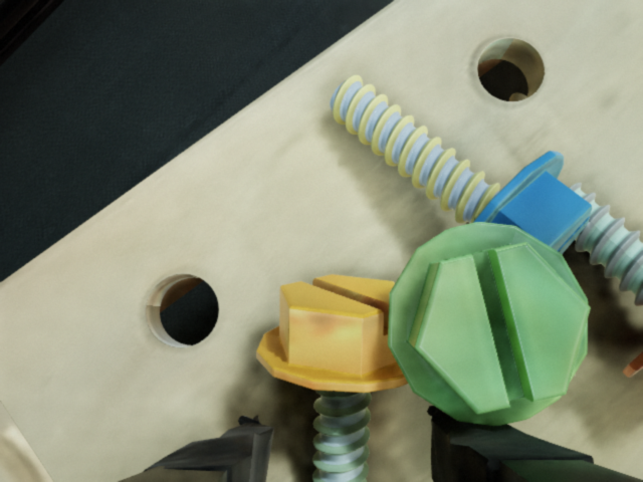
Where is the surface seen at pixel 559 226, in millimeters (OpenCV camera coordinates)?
(42, -3, 111)

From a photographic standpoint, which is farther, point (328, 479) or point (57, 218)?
point (57, 218)

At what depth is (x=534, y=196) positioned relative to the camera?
4.52 inches

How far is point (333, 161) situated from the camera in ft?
0.48

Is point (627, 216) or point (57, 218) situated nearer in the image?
point (627, 216)

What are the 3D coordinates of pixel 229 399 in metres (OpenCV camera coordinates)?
(-0.020, 0.035, 0.138)

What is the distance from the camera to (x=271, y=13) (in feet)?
0.94

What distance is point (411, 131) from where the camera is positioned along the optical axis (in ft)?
0.43

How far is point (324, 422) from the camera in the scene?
124mm

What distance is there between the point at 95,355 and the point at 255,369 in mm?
36

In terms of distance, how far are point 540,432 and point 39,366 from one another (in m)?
0.11

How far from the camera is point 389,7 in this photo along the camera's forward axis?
0.491ft

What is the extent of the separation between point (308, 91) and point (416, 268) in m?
0.06

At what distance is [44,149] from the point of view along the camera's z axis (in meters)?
0.28

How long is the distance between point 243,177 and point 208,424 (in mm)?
56

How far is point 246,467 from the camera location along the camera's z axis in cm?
9.3

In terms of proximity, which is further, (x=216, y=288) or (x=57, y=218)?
(x=57, y=218)

